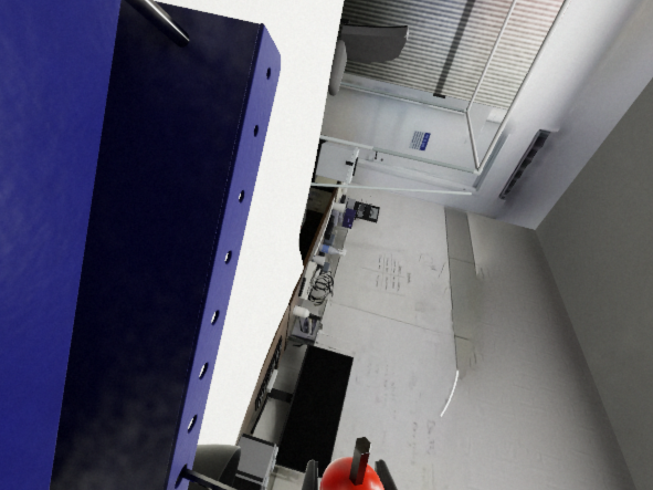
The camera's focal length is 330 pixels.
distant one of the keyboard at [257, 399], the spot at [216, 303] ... the keyboard at [257, 399]
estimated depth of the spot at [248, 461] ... 159.4cm
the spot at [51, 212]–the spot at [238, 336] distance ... 45.7cm
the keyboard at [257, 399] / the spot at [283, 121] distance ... 182.4cm
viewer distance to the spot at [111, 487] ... 11.3cm
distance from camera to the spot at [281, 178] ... 46.6cm
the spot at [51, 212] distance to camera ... 4.2cm
